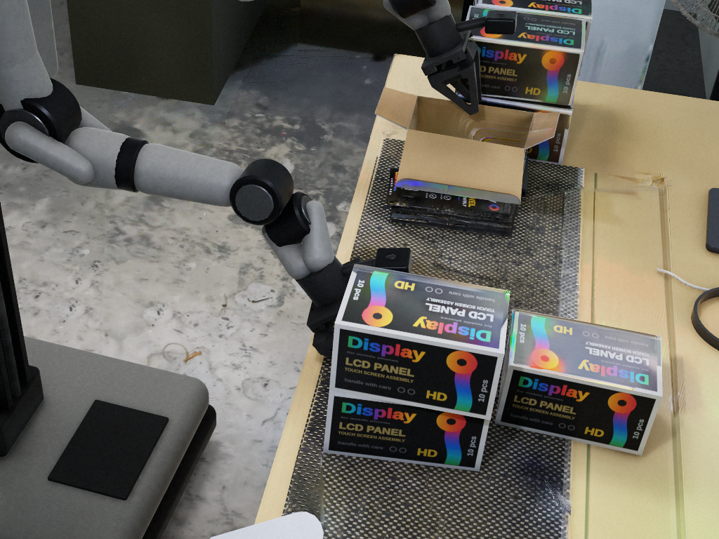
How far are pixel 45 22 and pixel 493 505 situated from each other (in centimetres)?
89.2

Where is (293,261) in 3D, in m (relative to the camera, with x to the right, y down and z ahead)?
(-0.079, -0.010, 1.362)

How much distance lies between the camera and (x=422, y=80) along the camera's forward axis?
197.5 centimetres

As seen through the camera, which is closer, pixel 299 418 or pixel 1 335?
pixel 299 418

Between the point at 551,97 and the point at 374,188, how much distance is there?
306mm

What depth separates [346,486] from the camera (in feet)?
4.215

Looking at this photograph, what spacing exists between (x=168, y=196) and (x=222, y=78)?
2.078 m

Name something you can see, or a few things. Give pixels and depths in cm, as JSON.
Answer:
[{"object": "black band", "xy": [709, 340], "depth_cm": 150.6}, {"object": "packet", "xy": [492, 223], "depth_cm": 163.4}, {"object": "fan", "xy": [713, 8], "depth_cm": 239.6}, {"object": "open cardboard box", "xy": [474, 168], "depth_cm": 162.9}]

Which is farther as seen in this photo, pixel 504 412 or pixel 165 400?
pixel 165 400

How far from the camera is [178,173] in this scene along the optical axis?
4.342 ft

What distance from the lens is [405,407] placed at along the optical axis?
1.259 meters

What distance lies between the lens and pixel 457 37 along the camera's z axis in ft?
5.240

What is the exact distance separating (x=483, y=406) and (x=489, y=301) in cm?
11.4

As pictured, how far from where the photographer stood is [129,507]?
6.457 ft

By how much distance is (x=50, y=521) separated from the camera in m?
1.931

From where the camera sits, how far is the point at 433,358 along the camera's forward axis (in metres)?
1.197

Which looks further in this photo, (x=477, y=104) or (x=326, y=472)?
(x=477, y=104)

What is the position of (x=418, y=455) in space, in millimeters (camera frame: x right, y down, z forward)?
(68, 215, 1307)
